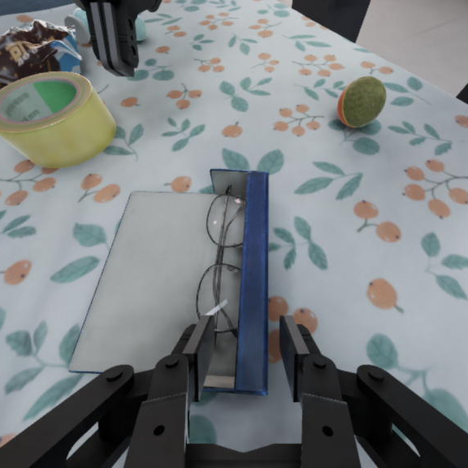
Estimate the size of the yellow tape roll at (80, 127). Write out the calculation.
Real size ≈ 11.2 cm
Edges: (21, 78), (77, 164)
Apparent size = √((77 - 21)² + (164 - 78)²) = 103 px
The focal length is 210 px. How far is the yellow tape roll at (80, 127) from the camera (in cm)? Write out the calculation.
Distance = focal length · real size / apparent size = 210 · 11.2 / 103 = 22.8 cm
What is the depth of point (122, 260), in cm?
18.2
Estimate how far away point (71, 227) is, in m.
0.196
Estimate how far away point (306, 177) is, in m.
0.226
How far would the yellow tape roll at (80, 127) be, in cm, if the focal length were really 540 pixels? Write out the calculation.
Distance = focal length · real size / apparent size = 540 · 11.2 / 103 = 58.7 cm
